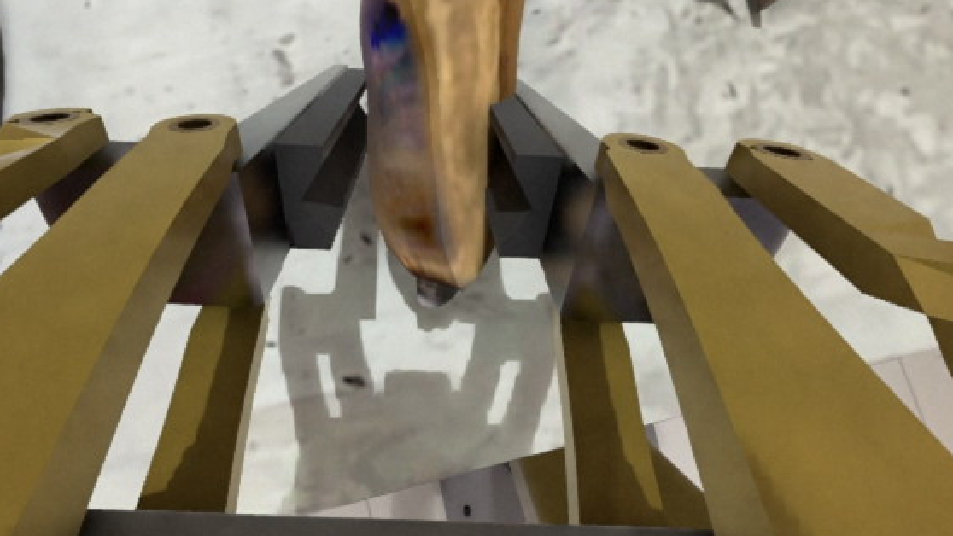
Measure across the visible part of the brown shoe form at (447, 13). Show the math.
Physical span ≈ 4.1 cm
Opposite edges: (358, 16), (522, 11)
Apparent span = sqrt((522 - 358)^2 + (16 - 11)^2) = 164 px
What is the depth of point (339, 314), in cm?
15.8
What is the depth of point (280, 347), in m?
0.158
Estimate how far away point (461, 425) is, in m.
0.152
